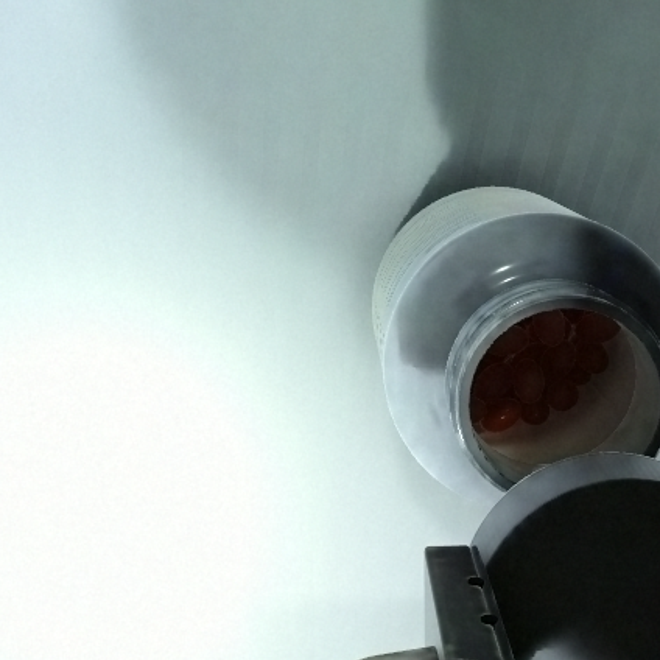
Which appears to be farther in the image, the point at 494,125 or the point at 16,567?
the point at 16,567

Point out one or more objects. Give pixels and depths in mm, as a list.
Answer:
- bottle (533, 365): 267 mm

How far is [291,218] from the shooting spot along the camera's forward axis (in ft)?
0.930

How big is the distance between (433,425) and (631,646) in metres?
0.066

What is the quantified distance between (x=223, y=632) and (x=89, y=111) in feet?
0.437

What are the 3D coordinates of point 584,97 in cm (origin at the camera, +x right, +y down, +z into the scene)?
(5.9, -5.4, 27.8)

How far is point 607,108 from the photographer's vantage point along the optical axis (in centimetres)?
27.9

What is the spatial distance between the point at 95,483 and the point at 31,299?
0.048 metres

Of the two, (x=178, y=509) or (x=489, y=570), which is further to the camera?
(x=178, y=509)

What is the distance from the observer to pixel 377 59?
276 mm

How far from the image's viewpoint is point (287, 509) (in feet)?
0.977

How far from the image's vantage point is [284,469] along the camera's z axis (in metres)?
0.296

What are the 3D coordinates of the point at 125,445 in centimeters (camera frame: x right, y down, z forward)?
(-5.0, 2.8, 29.4)

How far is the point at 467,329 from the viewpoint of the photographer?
0.203 metres

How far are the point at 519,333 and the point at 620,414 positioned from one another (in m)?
0.030

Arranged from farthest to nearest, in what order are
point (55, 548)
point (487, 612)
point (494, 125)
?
1. point (55, 548)
2. point (494, 125)
3. point (487, 612)

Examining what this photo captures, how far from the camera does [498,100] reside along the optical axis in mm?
278

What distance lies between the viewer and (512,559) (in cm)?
15.4
